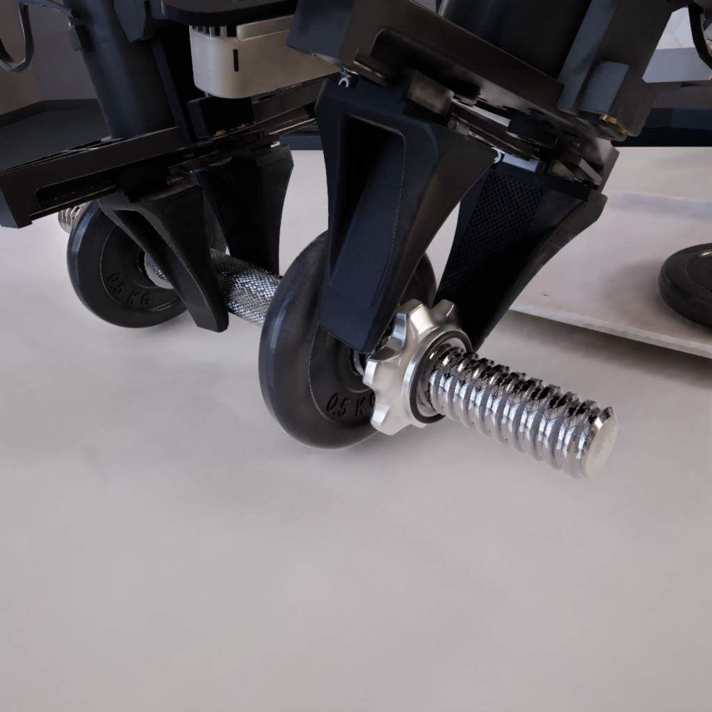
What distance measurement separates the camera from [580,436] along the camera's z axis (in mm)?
191

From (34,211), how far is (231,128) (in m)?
0.08

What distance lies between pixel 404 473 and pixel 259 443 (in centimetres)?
6.6

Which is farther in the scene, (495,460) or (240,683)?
(495,460)

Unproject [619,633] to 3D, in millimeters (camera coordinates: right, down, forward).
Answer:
(79, 83, 196)

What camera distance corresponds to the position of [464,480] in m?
0.26

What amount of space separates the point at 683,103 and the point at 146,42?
585mm

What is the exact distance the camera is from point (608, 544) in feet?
0.74

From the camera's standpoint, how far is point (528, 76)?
0.18 m

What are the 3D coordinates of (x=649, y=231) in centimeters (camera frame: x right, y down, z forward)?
(19.3, -8.2, 43.1)

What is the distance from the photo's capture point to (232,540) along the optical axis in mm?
239

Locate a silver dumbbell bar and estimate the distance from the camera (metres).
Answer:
[517, 396], 0.204 metres

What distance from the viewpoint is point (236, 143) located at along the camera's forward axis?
0.924 feet

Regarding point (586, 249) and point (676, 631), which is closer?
point (676, 631)

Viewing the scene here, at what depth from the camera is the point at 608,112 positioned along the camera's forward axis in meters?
0.18

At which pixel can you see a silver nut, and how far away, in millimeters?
[396,373], 223 millimeters

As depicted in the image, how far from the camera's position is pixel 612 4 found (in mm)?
174
